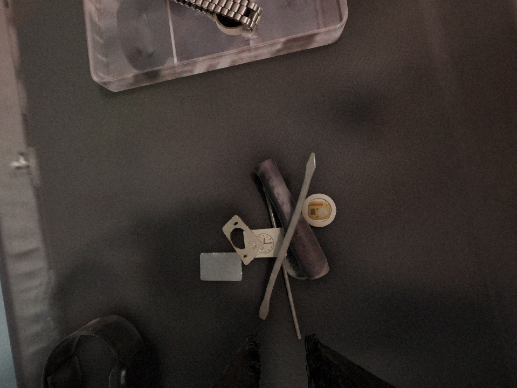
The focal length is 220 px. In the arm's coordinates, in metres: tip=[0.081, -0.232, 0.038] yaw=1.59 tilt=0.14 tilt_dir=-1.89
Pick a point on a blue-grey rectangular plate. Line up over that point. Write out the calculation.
Blue-grey rectangular plate: pixel (213, 263)
Where the gripper would land: (282, 277)
Offset right in the image: about -0.048 m
Offset up in the image: about 0.009 m
Image right, in the arm's axes = (cos(yaw), sin(yaw)) = (cos(1.59), sin(1.59)) = (-0.019, 1.000)
Image up, in the arm's axes = (-sin(yaw), cos(yaw)) = (-1.000, -0.019)
Move = offset right * image right + offset up * image up = -0.048 * (-0.019, 1.000) + 0.009 * (-1.000, -0.019) = (-0.008, -0.048) m
New position = tip + move = (0.081, -0.232) + (-0.008, -0.048) = (0.073, -0.280) m
Distance to move = sqrt((-0.008)^2 + (-0.048)^2) = 0.049 m
Lined up before moving (within 0.02 m)? 0.049 >= 0.02, so no
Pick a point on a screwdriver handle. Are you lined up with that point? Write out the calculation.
Screwdriver handle: pixel (303, 252)
Where the gripper would land: (282, 277)
Offset right in the image: about 0.012 m
Offset up in the image: about 0.022 m
Image right, in the arm's axes = (cos(yaw), sin(yaw)) = (cos(1.59), sin(1.59)) = (-0.019, 1.000)
Image up, in the arm's axes = (-sin(yaw), cos(yaw)) = (-1.000, -0.019)
Move = offset right * image right + offset up * image up = 0.012 * (-0.019, 1.000) + 0.022 * (-1.000, -0.019) = (-0.022, 0.012) m
New position = tip + move = (0.081, -0.232) + (-0.022, 0.012) = (0.059, -0.220) m
Distance to move = sqrt((-0.022)^2 + 0.012^2) = 0.025 m
Lined up (within 0.02 m)? 0.025 >= 0.02, so no
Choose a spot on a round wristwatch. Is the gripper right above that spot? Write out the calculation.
Round wristwatch: pixel (230, 10)
Where the gripper would land: (282, 277)
Offset right in the image: about -0.034 m
Offset up in the image: about 0.178 m
Image right, in the arm's axes = (cos(yaw), sin(yaw)) = (cos(1.59), sin(1.59)) = (-0.019, 1.000)
Image up, in the arm's axes = (-sin(yaw), cos(yaw)) = (-1.000, -0.019)
Move = offset right * image right + offset up * image up = -0.034 * (-0.019, 1.000) + 0.178 * (-1.000, -0.019) = (-0.177, -0.037) m
New position = tip + move = (0.081, -0.232) + (-0.177, -0.037) = (-0.096, -0.269) m
Distance to move = sqrt((-0.177)^2 + (-0.037)^2) = 0.181 m
Lined up (within 0.02 m)? 0.181 >= 0.02, so no
